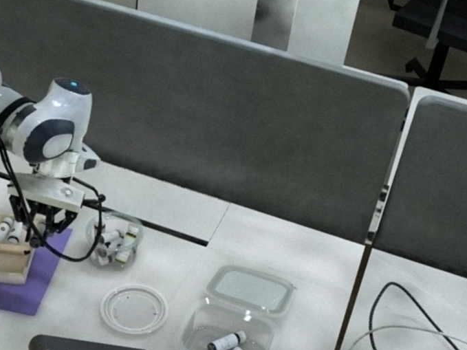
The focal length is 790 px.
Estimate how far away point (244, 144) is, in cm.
184.1
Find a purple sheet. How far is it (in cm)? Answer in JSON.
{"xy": [22, 298], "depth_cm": 156.7}
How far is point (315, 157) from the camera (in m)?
1.798
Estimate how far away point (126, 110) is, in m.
1.901
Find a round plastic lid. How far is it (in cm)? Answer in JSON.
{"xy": [135, 315], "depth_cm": 157.0}
